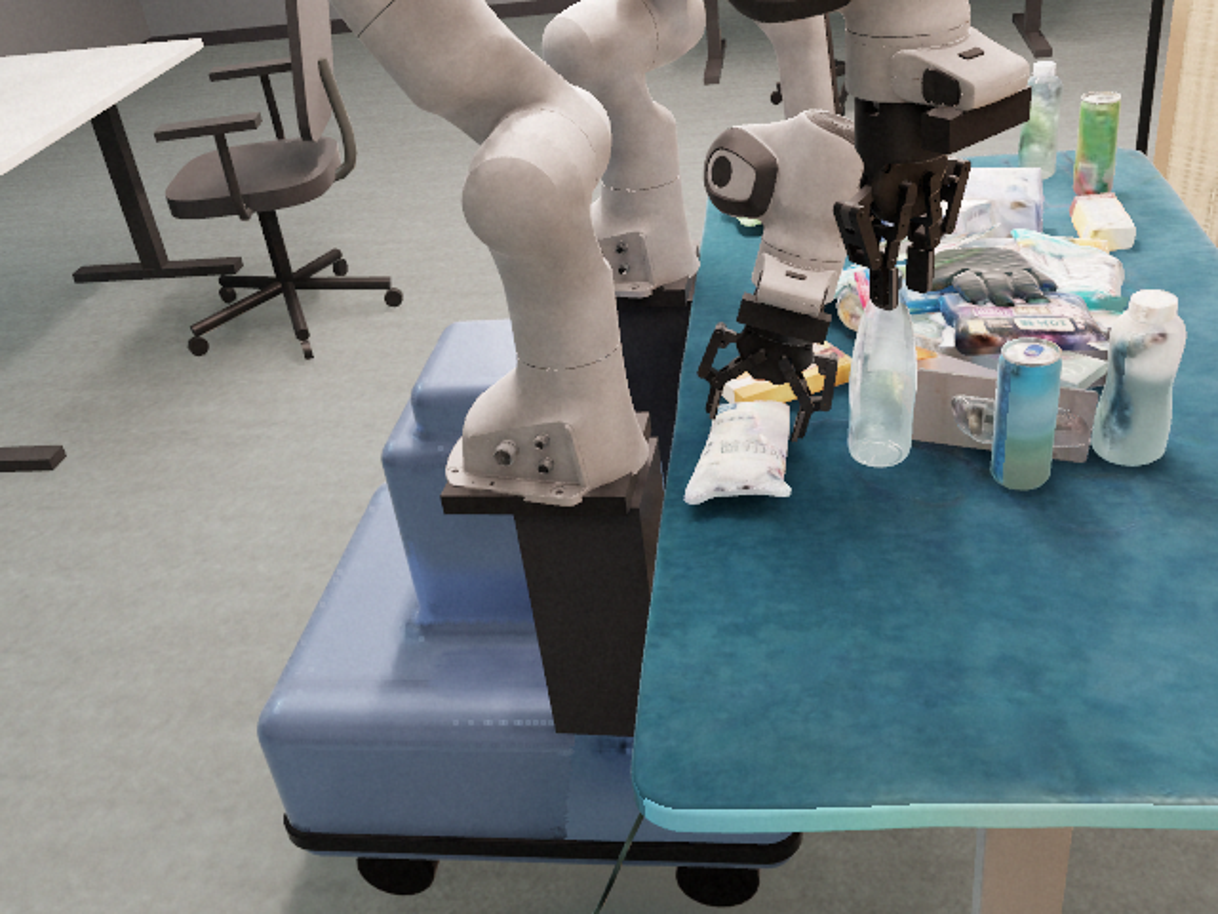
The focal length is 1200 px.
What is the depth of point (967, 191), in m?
1.661
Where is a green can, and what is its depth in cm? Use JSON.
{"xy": [1091, 132], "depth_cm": 175.6}
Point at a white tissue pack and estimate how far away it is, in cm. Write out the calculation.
Location: (741, 469)
Endpoints: (702, 452), (785, 452)
Apparent size = 785 - 702 = 83 px
Physical size: about 8.7 cm
Depth = focal length * physical size / apparent size = 1200 * 8.7 / 83 = 125.8 cm
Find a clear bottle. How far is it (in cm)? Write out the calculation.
Location: (895, 377)
Endpoints: (848, 377), (916, 377)
Apparent size = 916 - 848 = 68 px
Physical size: about 6.8 cm
Depth = focal length * physical size / apparent size = 1200 * 6.8 / 68 = 120.0 cm
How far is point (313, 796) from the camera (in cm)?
162.2
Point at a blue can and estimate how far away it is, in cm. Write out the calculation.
Location: (1026, 463)
Endpoints: (1019, 489), (1032, 337)
Apparent size = sqrt((1032 - 1019)^2 + (489 - 337)^2) = 153 px
Physical size: about 15.2 cm
Depth = focal length * physical size / apparent size = 1200 * 15.2 / 153 = 119.2 cm
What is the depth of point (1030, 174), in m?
1.673
